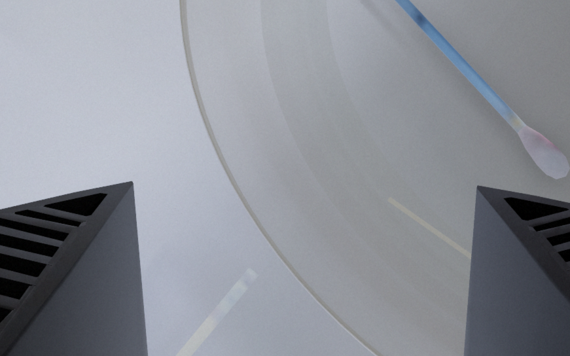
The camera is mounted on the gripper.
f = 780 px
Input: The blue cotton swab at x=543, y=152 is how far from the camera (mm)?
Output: approximately 170 millimetres
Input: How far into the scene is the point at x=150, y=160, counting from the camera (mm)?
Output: approximately 183 millimetres
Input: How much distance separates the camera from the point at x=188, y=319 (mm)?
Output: approximately 169 millimetres
